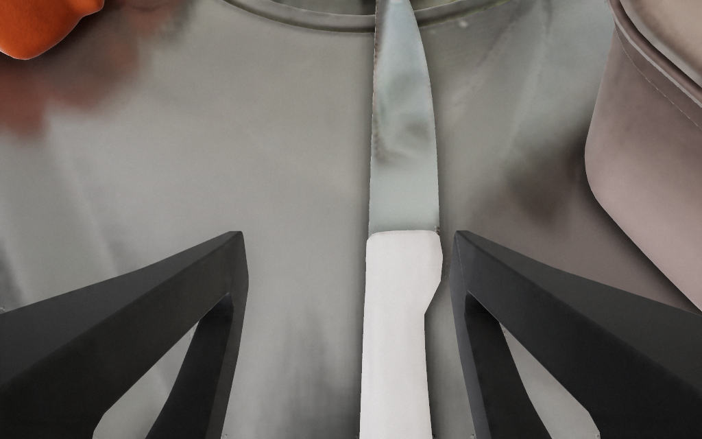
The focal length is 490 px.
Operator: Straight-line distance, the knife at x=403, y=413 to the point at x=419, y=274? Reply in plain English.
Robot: It's about 39 mm.
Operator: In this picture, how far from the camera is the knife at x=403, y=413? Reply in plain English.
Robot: Depth: 132 mm.
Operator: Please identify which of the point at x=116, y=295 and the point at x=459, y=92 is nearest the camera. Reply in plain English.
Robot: It's the point at x=116, y=295.
